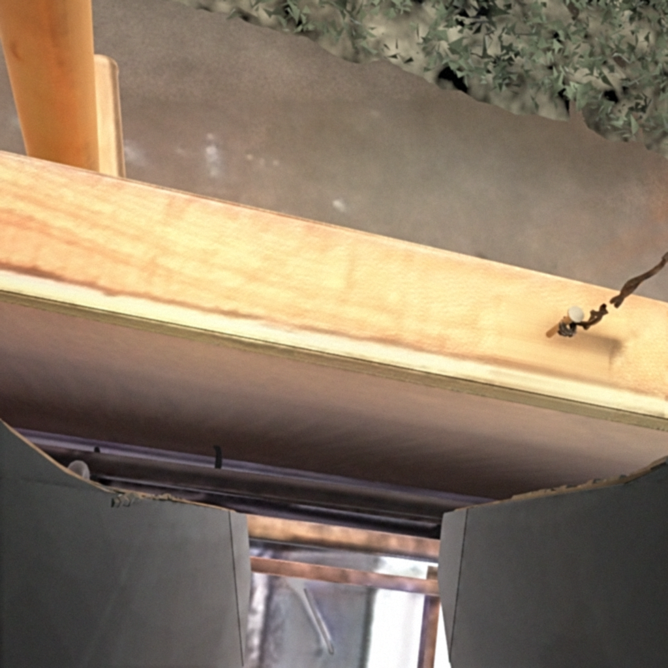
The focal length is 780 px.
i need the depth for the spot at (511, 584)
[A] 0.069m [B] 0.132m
A

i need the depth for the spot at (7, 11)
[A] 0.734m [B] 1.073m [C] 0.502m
C

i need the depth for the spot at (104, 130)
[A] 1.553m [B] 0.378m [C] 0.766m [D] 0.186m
A

